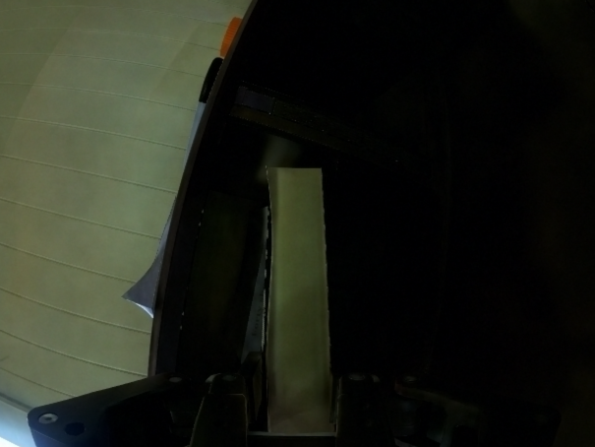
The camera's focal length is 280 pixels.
Where does the spot at pixel <233, 253> sit, left or right, with respect to the gripper?
left
Report fingertip-to-spot at pixel <413, 336> range. Answer in cm.
roughly 19.1cm
Which way is the spot at pixel <534, 319> from the hand, and how far along each of the hand's axes (cm)?
18.3cm right, 0.7cm up, 1.9cm forward
How far away along the pointing direction is the spot at pixel <233, 253> from the gripper fingertips (cm)?
roughly 30.8cm
